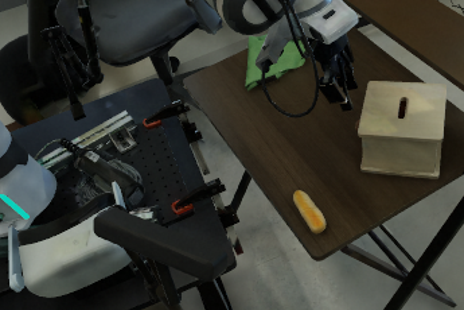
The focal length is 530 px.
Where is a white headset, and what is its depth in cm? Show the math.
Position in the image: (67, 260)
Edges: (57, 219), (86, 285)
Size in the image = sqrt((86 - 57)**2 + (285 - 219)**2) = 72 px
Physical size ~ 12.1 cm
Depth = focal length * physical size / size in the image = 530 * 12.1 / 72 = 89.1 cm
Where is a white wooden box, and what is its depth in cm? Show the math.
Position in the image: (413, 144)
Edges: (395, 174), (403, 82)
Size in the image = sqrt((403 - 395)**2 + (174 - 82)**2) = 92 px
Physical size ~ 18.2 cm
Depth = focal length * physical size / size in the image = 530 * 18.2 / 92 = 104.8 cm
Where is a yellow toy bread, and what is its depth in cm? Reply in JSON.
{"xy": [300, 200], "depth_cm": 99.9}
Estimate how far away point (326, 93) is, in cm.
91.1
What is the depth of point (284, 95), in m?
1.231
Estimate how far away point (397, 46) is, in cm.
238.2
